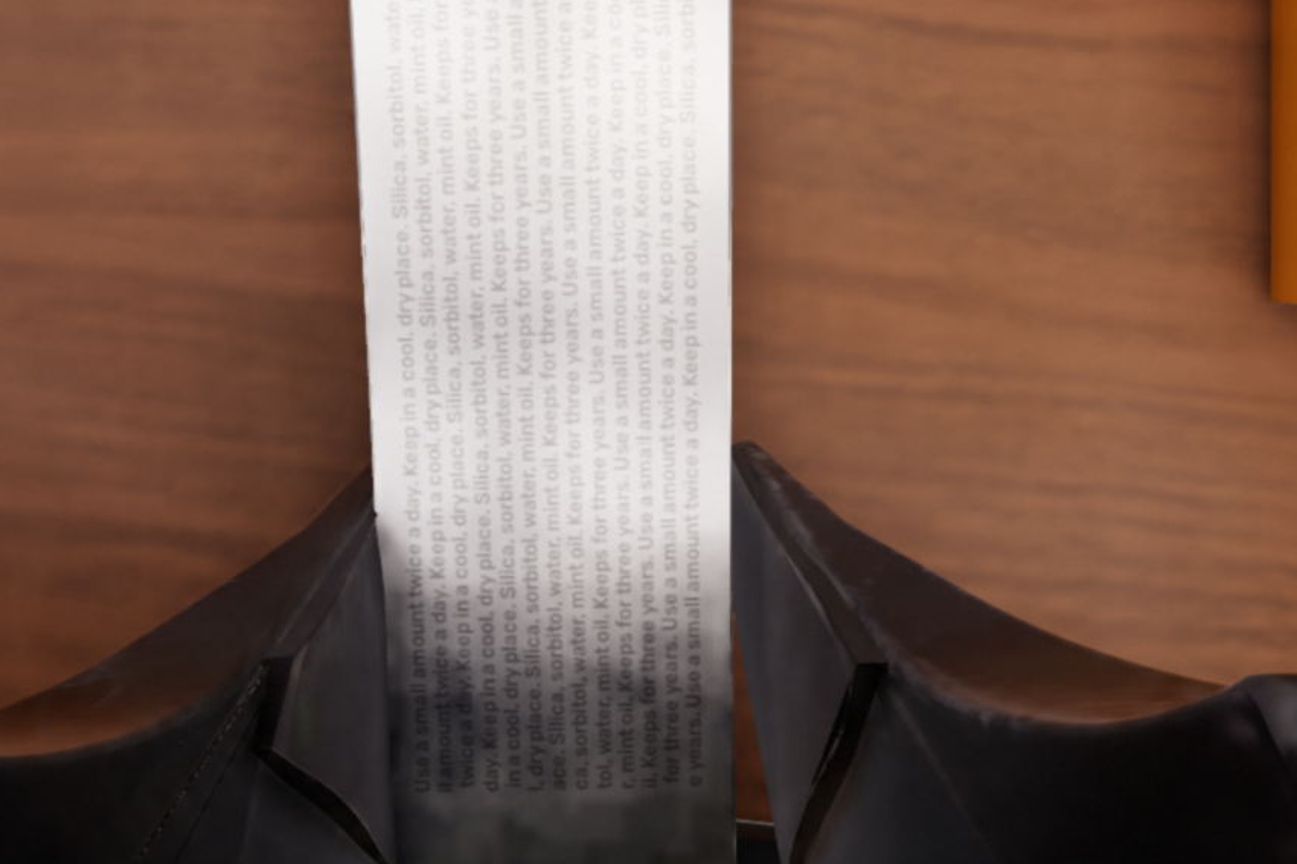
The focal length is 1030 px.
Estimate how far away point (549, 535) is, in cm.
12.1
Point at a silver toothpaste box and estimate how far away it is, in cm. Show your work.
Position in the image: (573, 99)
Edges: (364, 276), (731, 271)
Size in pixels = sqrt((731 - 364)^2 + (276 - 271)^2) = 367 px
True size ≈ 4.2 cm
Depth = focal length * true size / size in pixels = 1030 * 4.2 / 367 = 11.8 cm
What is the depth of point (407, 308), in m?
0.118
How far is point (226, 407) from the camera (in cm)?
16.2
